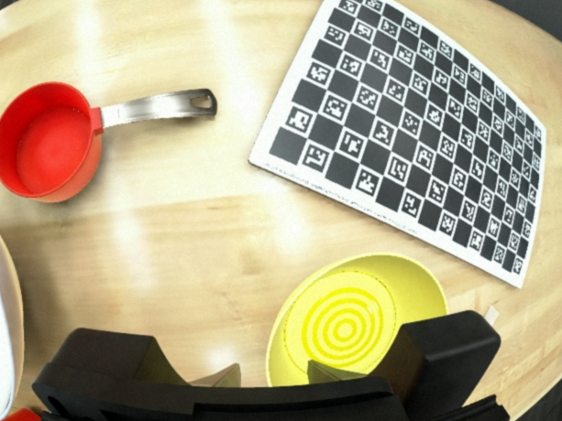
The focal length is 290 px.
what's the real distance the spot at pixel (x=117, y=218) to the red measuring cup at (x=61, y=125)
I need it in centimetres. 8.0 centimetres.
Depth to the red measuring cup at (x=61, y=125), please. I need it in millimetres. 153 millimetres.
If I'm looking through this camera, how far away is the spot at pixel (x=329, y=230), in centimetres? 19.2 centimetres.
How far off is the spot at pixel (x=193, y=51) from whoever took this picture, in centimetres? 17.9 centimetres.
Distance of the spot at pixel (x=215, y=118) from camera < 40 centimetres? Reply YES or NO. YES.
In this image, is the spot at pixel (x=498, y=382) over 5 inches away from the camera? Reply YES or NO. YES.
